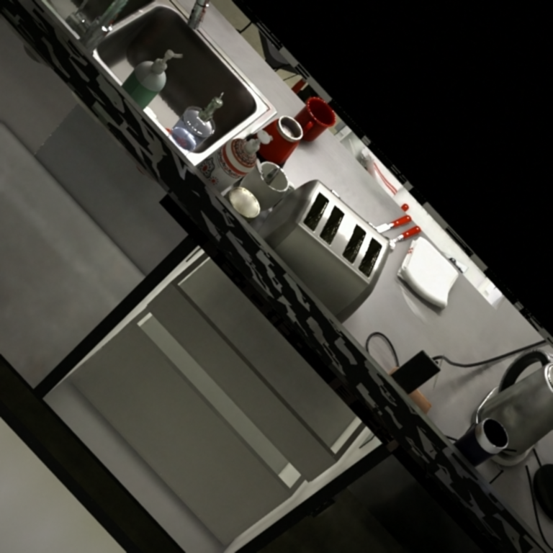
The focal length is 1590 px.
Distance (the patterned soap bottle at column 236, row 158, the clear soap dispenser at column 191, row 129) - 0.15 m
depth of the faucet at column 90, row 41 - 3.77 m
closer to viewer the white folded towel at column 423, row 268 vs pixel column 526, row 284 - Pixel column 526, row 284
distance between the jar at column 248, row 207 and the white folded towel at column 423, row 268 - 0.62 m
